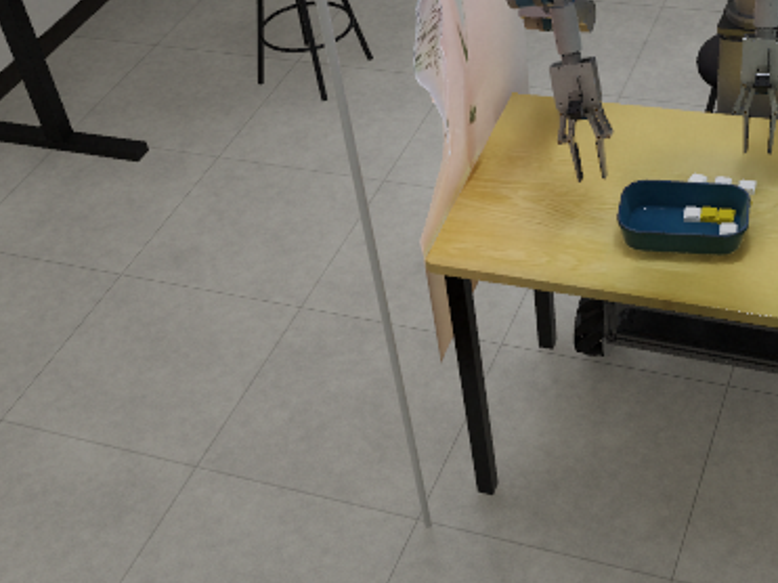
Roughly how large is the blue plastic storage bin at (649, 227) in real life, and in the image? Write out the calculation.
True span ≈ 24.8 cm
Opposite edges: (616, 214), (748, 220)
Apparent span = sqrt((748 - 616)^2 + (220 - 214)^2) = 132 px
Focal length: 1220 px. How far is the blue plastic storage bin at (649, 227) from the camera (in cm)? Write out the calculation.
Depth = focal length * true span / apparent span = 1220 * 24.8 / 132 = 229.2 cm
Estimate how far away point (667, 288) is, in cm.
224.0
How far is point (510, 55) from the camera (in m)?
2.756
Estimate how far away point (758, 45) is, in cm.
228.4
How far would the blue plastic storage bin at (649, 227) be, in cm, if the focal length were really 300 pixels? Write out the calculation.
Depth = focal length * true span / apparent span = 300 * 24.8 / 132 = 56.4 cm
